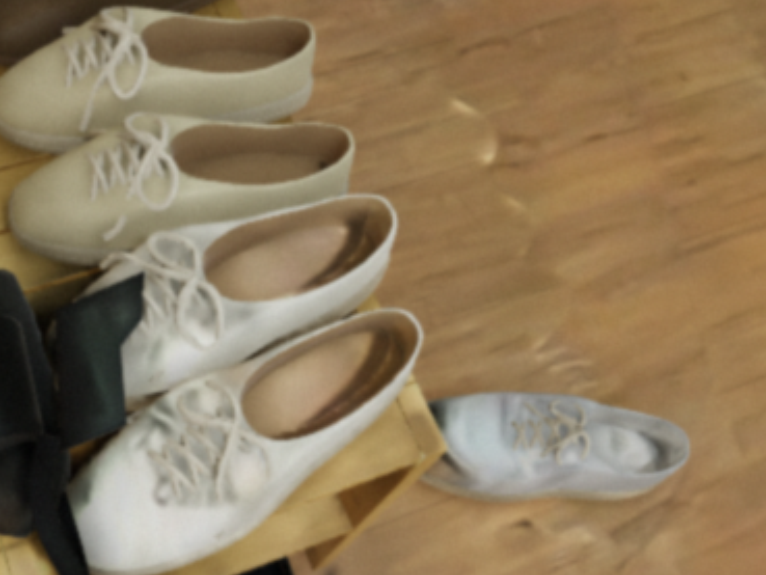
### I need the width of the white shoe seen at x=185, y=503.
8.7 cm.

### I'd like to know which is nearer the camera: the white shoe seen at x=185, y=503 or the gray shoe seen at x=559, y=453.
The white shoe.

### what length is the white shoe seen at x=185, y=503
21.2 cm.

